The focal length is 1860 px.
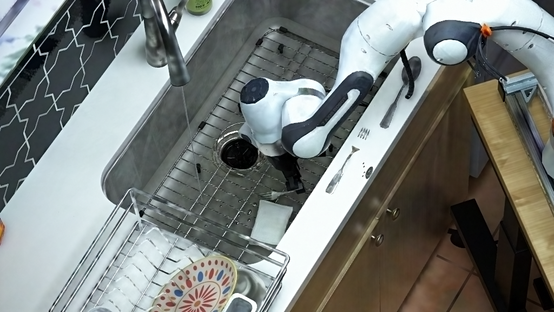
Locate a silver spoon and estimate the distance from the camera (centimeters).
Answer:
(385,125), 400.5 centimeters

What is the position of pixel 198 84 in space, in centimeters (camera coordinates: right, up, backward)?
(-17.9, 16.2, -424.0)

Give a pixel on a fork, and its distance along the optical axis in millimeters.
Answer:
(338, 177), 3941 millimeters

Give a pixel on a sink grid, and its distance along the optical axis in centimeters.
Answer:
(282, 29), 441.6 centimeters

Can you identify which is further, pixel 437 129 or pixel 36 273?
pixel 437 129

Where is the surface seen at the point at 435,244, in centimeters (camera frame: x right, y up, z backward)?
(40.9, -22.8, -481.7)

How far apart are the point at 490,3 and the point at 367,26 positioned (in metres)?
0.251

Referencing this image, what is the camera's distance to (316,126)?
150.59 inches

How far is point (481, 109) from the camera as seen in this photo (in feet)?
13.983

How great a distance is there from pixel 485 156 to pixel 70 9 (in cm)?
142.8

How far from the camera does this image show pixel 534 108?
4.255 meters

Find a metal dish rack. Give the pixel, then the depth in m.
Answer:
(275,291), 3.719 m

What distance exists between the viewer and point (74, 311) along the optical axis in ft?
12.515

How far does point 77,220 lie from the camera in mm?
3926

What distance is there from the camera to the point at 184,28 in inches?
164.15

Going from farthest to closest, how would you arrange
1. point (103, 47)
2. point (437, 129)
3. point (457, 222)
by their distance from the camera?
1. point (457, 222)
2. point (437, 129)
3. point (103, 47)

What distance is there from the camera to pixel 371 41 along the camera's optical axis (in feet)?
12.250

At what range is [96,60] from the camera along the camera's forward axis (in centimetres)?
405.4

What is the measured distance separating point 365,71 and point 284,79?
59.9 cm

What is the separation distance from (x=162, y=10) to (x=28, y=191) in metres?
0.527

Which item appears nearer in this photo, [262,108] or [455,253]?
[262,108]

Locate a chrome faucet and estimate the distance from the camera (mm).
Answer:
(177,13), 4097 mm
